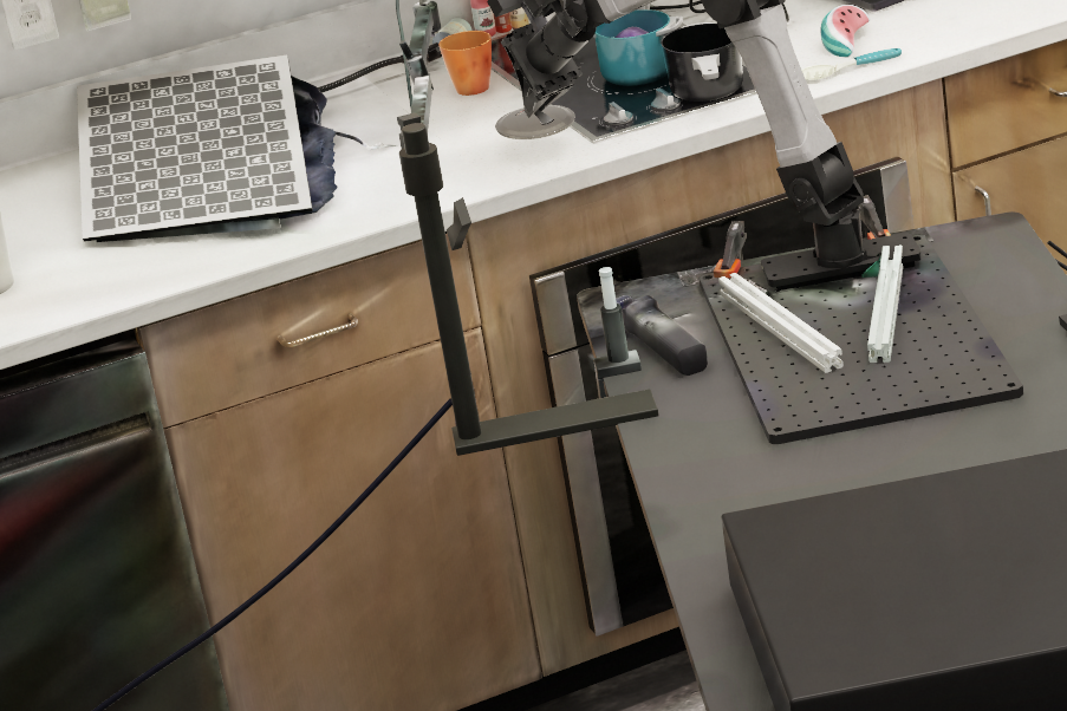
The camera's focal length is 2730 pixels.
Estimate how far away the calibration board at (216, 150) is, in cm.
400.3
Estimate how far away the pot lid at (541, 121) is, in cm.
383.6
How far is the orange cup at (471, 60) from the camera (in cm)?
424.2
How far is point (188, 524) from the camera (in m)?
3.69
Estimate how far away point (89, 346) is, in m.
3.97
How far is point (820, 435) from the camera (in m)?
3.15
